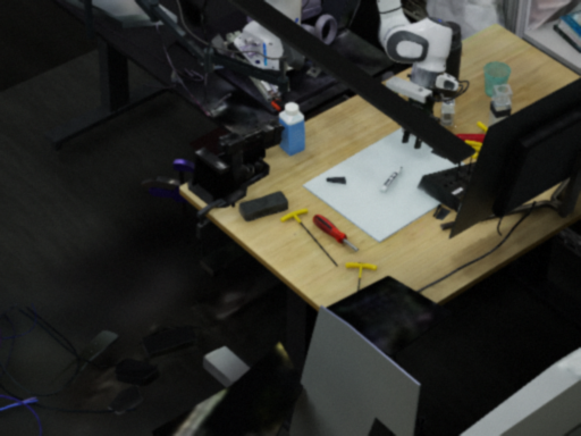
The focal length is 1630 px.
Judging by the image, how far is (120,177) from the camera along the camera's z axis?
5.590m

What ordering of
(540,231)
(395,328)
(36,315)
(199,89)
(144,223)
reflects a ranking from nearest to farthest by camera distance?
(395,328), (540,231), (199,89), (36,315), (144,223)

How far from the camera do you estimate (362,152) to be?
451.9 centimetres

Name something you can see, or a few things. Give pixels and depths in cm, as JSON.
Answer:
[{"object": "black eraser", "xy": [252, 211], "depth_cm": 429.5}, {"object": "black monitor", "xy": [553, 141], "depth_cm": 401.4}]

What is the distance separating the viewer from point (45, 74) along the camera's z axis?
6.019m

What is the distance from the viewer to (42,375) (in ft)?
16.106

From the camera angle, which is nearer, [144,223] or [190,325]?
[190,325]

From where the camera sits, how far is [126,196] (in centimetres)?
551.6

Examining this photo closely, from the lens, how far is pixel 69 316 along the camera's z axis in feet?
16.715

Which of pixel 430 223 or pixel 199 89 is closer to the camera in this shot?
pixel 430 223

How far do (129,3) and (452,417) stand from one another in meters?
1.592

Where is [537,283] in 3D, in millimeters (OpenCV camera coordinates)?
(781, 207, 5165)

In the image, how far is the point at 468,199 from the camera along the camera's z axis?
4051mm

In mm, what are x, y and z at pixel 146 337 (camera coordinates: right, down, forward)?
(-440, 367, 4996)

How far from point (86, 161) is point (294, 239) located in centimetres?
158.3

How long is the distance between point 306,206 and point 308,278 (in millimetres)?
278

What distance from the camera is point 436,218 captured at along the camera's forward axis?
4326mm

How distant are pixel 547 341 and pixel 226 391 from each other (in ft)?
4.782
